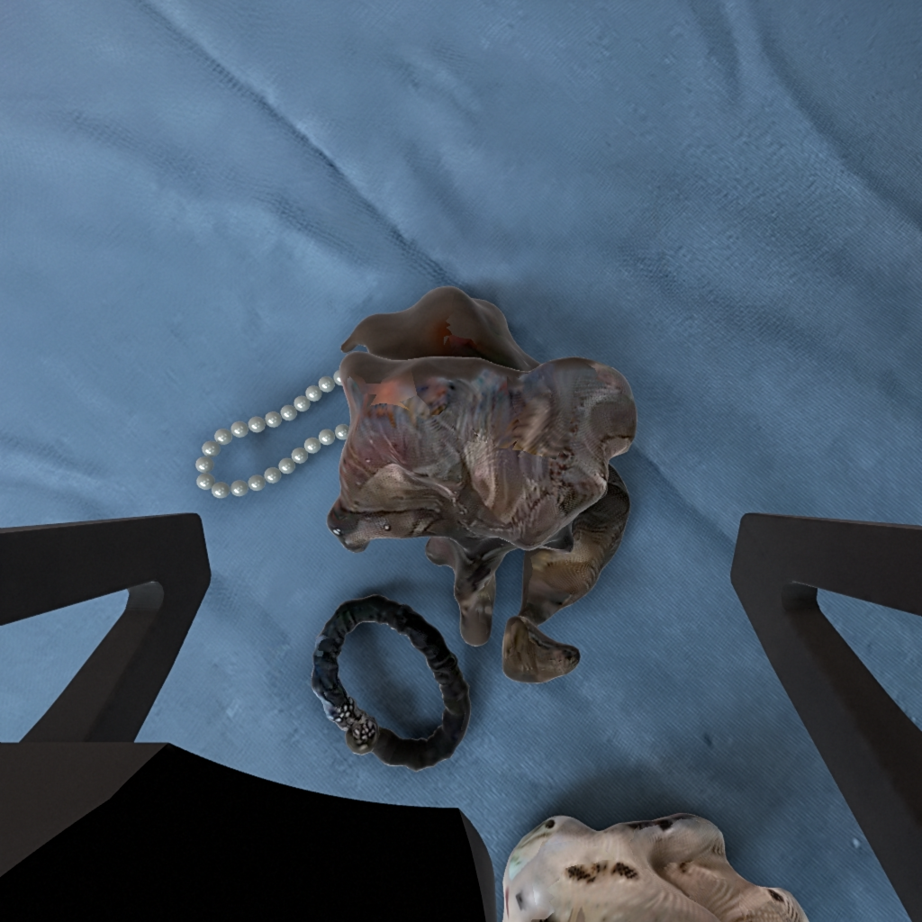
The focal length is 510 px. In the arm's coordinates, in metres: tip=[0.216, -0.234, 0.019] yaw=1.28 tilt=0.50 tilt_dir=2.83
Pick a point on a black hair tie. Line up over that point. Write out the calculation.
Black hair tie: pixel (404, 619)
Going straight down, the gripper lands at: (465, 547)
Offset right in the picture ≈ -0.020 m
Offset up in the picture ≈ -0.024 m
Picture right, in the arm's axes = (cos(yaw), sin(yaw)) = (cos(1.28), sin(1.28)) = (0.287, 0.958)
Picture up, in the arm's axes = (-sin(yaw), cos(yaw)) = (-0.958, 0.287)
Move = offset right · picture right + offset up · picture up = -0.020 · (0.287, 0.958) + (-0.024) · (-0.958, 0.287) = (0.017, -0.026) m
Goal = tip + move = (0.216, -0.234) + (0.017, -0.026) = (0.233, -0.260) m
Length of the move = √(0.017² + (-0.026)²) = 0.031 m
Lined up before the move (within 0.02 m)? 0.031 ≥ 0.02, so no
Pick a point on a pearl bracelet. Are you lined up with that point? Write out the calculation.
Pearl bracelet: pixel (239, 488)
Going straight down, the gripper lands at: (465, 547)
Offset right in the picture ≈ -0.078 m
Offset up in the picture ≈ 0.019 m
Picture right, in the arm's axes = (cos(yaw), sin(yaw)) = (cos(1.28), sin(1.28)) = (0.287, 0.958)
Picture up, in the arm's axes = (-sin(yaw), cos(yaw)) = (-0.958, 0.287)
Move = offset right · picture right + offset up · picture up = -0.078 · (0.287, 0.958) + 0.019 · (-0.958, 0.287) = (-0.041, -0.069) m
Goal = tip + move = (0.216, -0.234) + (-0.041, -0.069) = (0.175, -0.303) m
Length of the move = √((-0.041)² + (-0.069)²) = 0.080 m
Lined up (within 0.02 m)? 0.080 ≥ 0.02, so no
